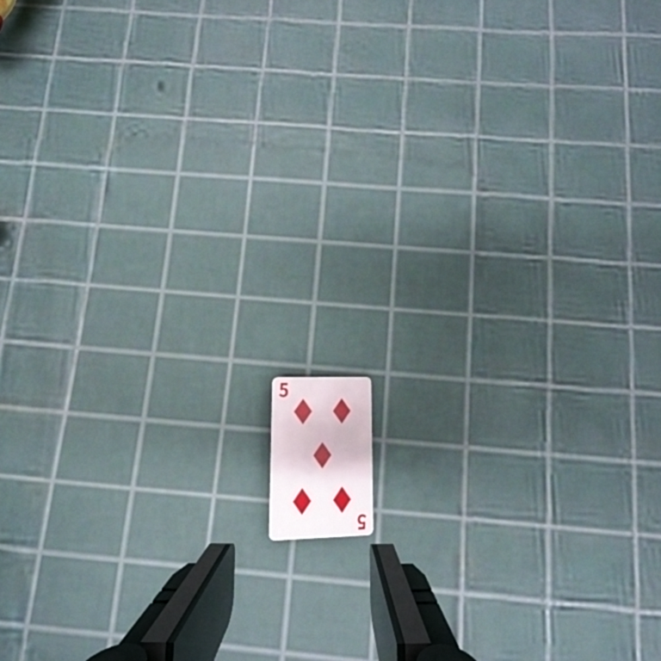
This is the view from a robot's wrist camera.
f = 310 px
the point at (214, 476) camera distance ... 179 mm
the playing card @ (323, 491) camera depth ... 172 mm
the point at (318, 388) to the playing card @ (323, 491) straight line ... 56 mm
